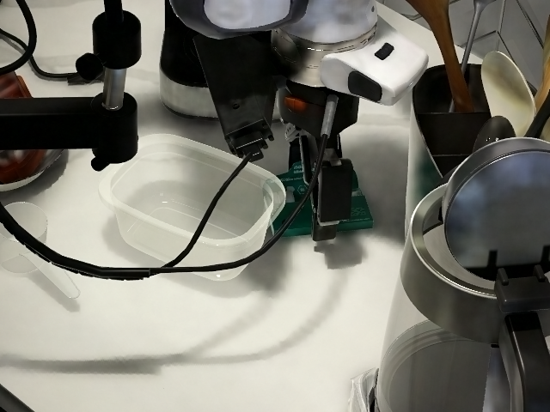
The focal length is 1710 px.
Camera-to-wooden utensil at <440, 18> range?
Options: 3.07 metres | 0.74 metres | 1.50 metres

1.50 metres

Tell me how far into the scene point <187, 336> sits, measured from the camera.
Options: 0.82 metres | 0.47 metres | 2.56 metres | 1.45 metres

1.45 metres

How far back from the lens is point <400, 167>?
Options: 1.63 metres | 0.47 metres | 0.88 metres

1.63 metres

